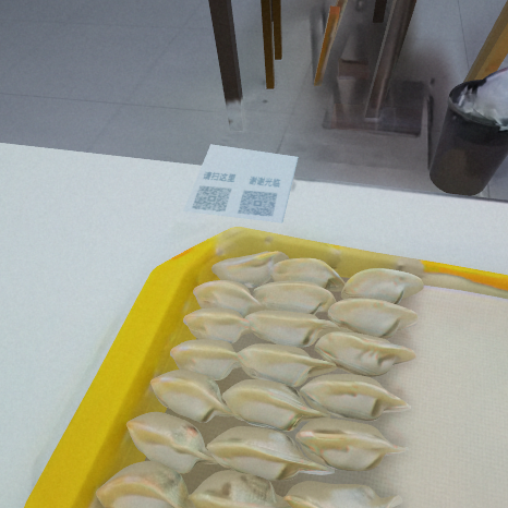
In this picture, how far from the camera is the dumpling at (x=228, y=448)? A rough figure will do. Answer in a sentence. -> The range from the camera to the dumpling at (x=228, y=448) is 20 cm.
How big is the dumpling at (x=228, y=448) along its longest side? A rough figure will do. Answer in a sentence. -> The true length of the dumpling at (x=228, y=448), not its pixel size, is 7 cm.
